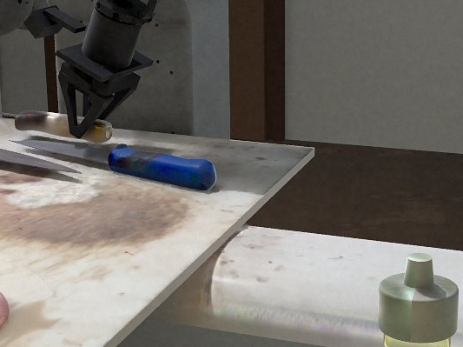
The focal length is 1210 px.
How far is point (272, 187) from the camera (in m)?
1.26
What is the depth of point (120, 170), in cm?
131.2
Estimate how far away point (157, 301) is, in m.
0.99
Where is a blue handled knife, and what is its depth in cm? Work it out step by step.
Position in the image: (168, 165)
Endpoints: (111, 171), (116, 146)
Apparent size = √((116 - 111)² + (171 - 146)²) = 25 px
True size ≈ 2.8 cm
Distance from the camera = focal length × true size / apparent size = 1210 × 2.8 / 25 = 135.5 cm
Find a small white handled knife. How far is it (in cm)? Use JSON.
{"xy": [42, 119], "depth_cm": 142.2}
